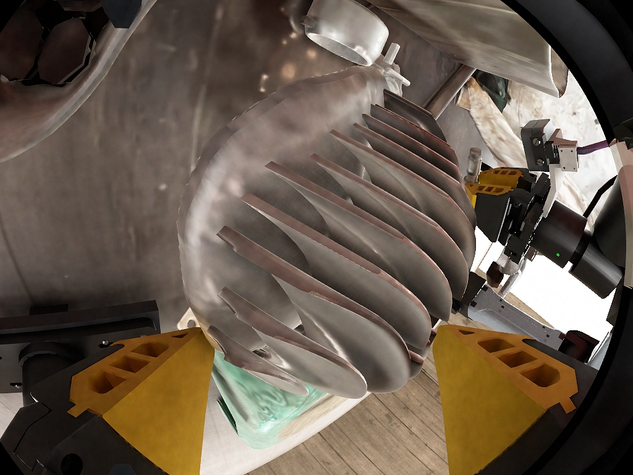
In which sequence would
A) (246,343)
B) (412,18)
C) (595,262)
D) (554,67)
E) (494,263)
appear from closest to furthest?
(246,343) → (595,262) → (412,18) → (554,67) → (494,263)

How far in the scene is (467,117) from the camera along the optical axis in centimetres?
41.1

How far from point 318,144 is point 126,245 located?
0.19 metres

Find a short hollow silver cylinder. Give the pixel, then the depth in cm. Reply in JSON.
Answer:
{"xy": [339, 20], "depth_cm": 13.4}

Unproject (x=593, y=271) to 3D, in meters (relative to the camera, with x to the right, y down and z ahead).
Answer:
(0.245, 0.030, 0.134)

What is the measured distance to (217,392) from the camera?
0.38 meters

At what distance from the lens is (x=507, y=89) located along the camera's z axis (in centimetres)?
36.9

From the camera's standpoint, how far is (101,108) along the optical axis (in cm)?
10.8

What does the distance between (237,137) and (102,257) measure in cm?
18.7

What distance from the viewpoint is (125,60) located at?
101mm

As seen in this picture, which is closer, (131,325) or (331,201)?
(331,201)

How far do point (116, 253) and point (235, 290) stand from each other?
0.17m

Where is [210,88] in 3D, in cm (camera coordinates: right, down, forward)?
(-7.4, -10.4, 14.9)

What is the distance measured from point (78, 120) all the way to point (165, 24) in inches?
3.20

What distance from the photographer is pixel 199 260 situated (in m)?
0.06

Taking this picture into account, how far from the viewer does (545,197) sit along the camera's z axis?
179mm

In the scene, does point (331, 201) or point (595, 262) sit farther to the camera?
point (595, 262)

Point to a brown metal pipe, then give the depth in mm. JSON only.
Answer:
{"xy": [447, 96], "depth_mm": 298}

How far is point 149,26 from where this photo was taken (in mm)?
98
